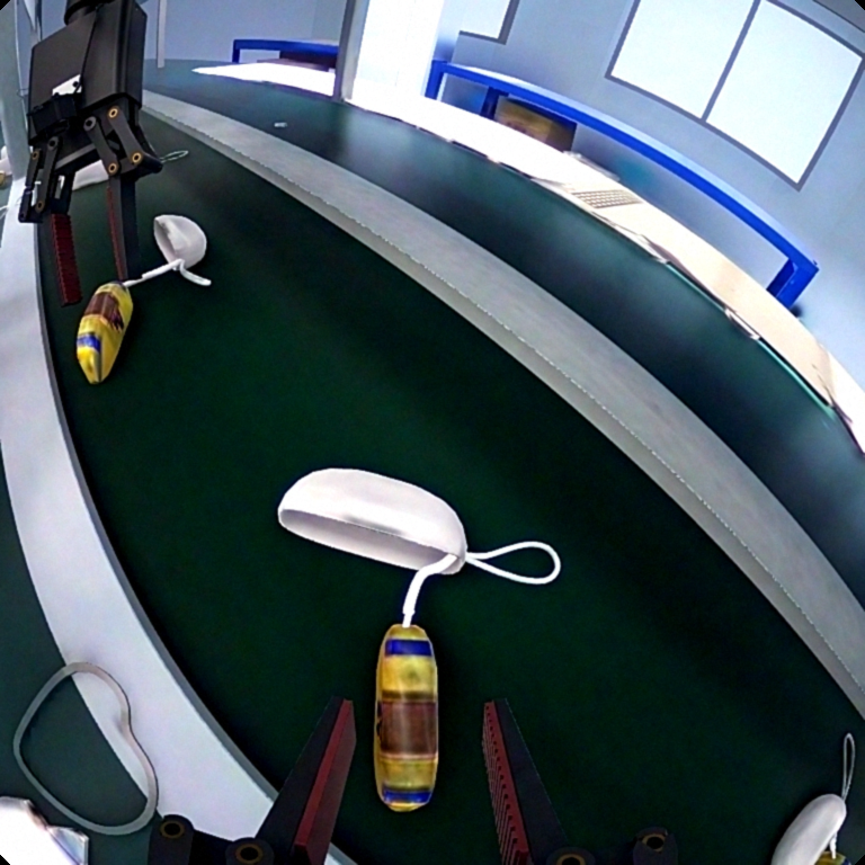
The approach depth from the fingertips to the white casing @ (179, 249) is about 15.0 centimeters.
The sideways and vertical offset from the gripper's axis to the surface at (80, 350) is 23.1 centimeters left and 16.5 centimeters up.
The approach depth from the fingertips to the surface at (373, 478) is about 7.9 centimeters.
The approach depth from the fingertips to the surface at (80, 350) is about 7.3 centimeters.
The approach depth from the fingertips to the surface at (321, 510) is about 5.5 centimeters.
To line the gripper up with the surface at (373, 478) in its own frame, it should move 2.5 centimeters left and 8.7 centimeters up.
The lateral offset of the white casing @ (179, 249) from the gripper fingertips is 21.1 centimeters left.
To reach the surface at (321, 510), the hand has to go left.
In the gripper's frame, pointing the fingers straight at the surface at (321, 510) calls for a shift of 4.6 centimeters left and 7.3 centimeters up.
